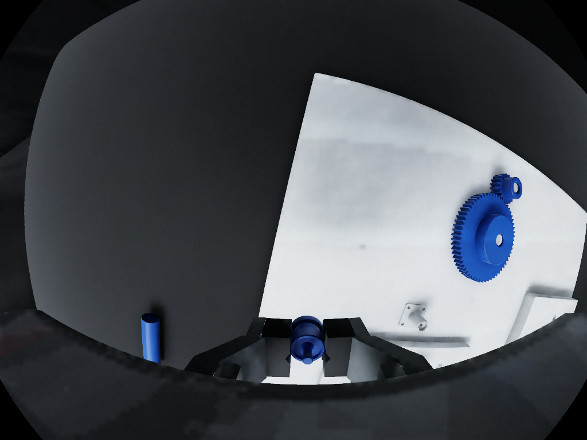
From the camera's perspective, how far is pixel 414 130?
4.95 inches

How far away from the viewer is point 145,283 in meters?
0.145

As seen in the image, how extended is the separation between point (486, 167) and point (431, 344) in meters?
0.136

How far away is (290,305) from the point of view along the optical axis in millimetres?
134

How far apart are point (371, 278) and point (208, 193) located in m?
0.115

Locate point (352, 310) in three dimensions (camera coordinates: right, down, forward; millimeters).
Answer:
(37, 57, 133)

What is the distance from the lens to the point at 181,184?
14.0cm

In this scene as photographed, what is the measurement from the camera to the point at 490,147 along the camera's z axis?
123 millimetres

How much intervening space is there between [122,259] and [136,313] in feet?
0.149

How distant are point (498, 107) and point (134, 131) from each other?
30.4cm

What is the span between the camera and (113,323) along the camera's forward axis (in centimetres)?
14.9

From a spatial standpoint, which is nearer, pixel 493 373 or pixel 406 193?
pixel 493 373

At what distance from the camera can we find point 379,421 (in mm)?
24

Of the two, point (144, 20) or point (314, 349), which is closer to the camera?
point (314, 349)

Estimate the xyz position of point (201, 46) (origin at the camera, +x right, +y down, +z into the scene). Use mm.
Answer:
(-72, -137, 134)

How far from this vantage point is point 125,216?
143mm

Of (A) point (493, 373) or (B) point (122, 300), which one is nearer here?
(A) point (493, 373)
